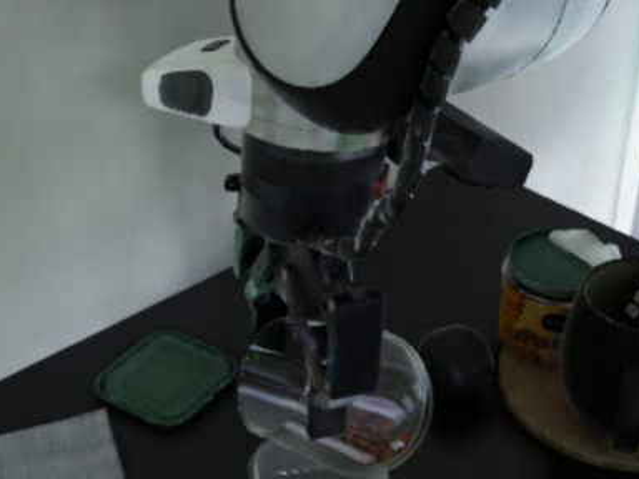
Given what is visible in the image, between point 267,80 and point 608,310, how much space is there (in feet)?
1.490

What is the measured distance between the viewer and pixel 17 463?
726 mm

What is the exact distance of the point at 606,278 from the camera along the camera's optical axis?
0.723 m

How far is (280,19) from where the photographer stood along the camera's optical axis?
1.151 ft

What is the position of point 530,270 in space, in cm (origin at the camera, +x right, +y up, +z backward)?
(16.3, -2.4, -78.5)

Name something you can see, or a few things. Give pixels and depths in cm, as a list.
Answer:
- round green lid (543,273): 78.1 cm

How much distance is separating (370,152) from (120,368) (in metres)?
0.370

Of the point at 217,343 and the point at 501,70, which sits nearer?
the point at 501,70

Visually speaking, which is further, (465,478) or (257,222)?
(465,478)

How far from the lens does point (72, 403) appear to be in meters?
0.780

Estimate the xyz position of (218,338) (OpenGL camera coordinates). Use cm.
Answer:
(-8.3, -8.1, -84.1)

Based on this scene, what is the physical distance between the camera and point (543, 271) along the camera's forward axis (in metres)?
0.783

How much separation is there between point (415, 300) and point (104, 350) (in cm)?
26.4

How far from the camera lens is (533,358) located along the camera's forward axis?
0.789m

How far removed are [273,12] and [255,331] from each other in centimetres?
30.8

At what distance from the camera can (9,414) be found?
77.1cm

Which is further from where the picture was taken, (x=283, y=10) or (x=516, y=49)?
(x=516, y=49)

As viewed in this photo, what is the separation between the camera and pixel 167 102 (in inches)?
20.48
